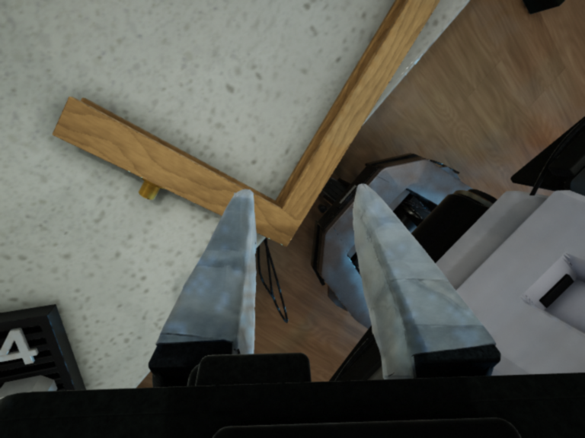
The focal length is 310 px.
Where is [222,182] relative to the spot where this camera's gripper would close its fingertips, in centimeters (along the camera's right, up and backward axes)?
(-3.8, 1.3, -4.3)

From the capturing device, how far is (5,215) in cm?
14.9

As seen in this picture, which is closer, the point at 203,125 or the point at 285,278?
the point at 203,125

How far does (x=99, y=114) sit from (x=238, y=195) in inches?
3.17

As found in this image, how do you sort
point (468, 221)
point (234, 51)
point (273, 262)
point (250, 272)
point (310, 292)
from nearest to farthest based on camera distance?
point (250, 272) < point (234, 51) < point (468, 221) < point (273, 262) < point (310, 292)

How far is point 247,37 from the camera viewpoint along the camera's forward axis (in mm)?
151

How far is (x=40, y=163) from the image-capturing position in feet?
0.48

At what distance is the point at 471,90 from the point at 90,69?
1.27 meters

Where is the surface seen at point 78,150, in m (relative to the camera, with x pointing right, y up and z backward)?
(-0.103, 0.033, -0.148)

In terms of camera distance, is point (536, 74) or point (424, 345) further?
point (536, 74)

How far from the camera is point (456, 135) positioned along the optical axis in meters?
1.15

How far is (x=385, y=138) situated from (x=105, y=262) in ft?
3.44

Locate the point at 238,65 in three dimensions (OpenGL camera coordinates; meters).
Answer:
(-0.027, 0.076, -0.154)

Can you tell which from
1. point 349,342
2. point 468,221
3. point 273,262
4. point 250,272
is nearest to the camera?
point 250,272

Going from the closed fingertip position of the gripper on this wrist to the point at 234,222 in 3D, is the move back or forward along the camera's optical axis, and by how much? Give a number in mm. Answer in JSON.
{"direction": "back", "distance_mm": 23}

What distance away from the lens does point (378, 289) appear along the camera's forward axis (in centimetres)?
7.8

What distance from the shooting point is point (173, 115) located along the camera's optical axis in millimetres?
154

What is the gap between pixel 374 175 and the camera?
0.82 metres

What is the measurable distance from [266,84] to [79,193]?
0.359 feet

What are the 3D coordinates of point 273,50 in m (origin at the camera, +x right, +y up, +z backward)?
(-0.010, 0.085, -0.156)

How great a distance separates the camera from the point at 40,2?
0.13m

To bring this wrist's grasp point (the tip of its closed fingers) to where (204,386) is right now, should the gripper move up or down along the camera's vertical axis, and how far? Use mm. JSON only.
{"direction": "down", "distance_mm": 30}

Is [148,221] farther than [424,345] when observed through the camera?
Yes

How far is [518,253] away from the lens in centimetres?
26.8

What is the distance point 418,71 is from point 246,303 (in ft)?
3.82

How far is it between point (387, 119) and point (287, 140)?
3.237 feet

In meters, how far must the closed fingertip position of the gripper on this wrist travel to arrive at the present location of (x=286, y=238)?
0.06
